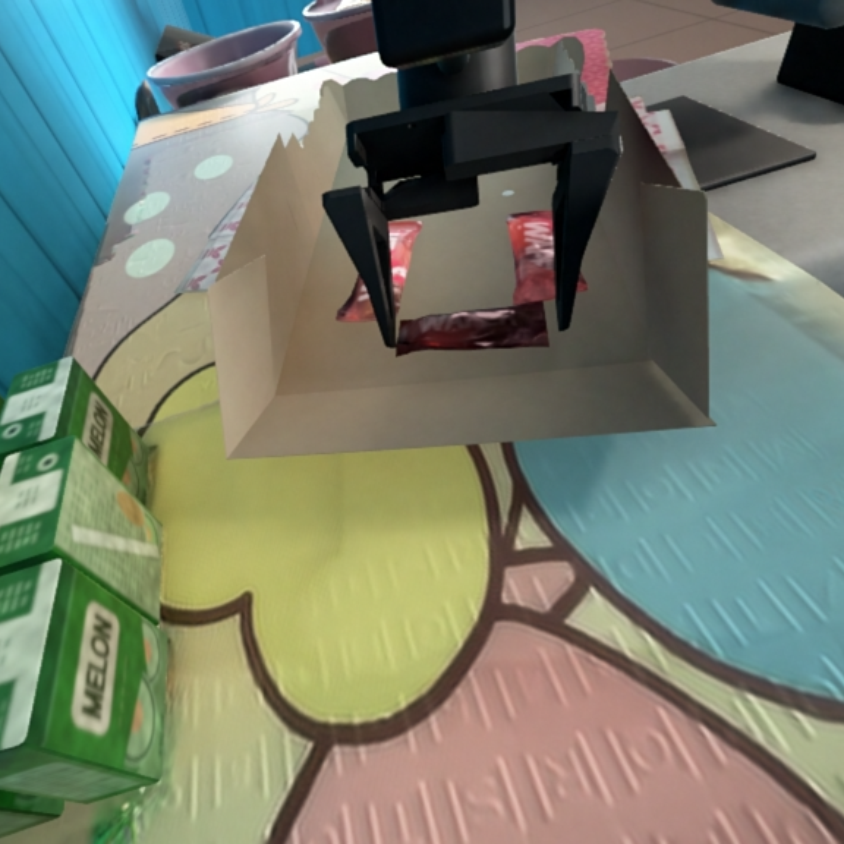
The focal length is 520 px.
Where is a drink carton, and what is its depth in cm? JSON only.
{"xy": [95, 693], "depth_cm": 15.4}
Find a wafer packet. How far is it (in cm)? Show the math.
Position in the image: (525, 328)
Endpoints: (398, 333), (546, 323)
Apparent span = sqrt((546 - 398)**2 + (333 - 323)**2) = 148 px
Actual span ~ 7.7 cm
Depth = focal length * actual span / apparent span = 520 * 7.7 / 148 = 27.1 cm
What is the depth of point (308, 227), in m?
0.366
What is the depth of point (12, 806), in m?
0.156
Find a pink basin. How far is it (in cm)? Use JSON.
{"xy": [213, 57], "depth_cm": 88.4}
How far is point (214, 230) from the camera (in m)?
0.430
